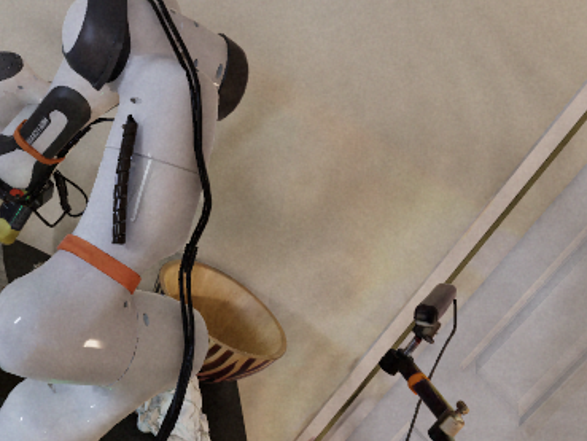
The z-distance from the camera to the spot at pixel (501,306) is 6 ft.
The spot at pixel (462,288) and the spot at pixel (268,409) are 2 ft apart.
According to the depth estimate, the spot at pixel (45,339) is 2 ft from the camera.
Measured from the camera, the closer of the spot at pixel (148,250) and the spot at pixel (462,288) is the spot at pixel (148,250).
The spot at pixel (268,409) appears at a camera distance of 6 ft.
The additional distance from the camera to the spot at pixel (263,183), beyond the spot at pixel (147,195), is 3 ft.
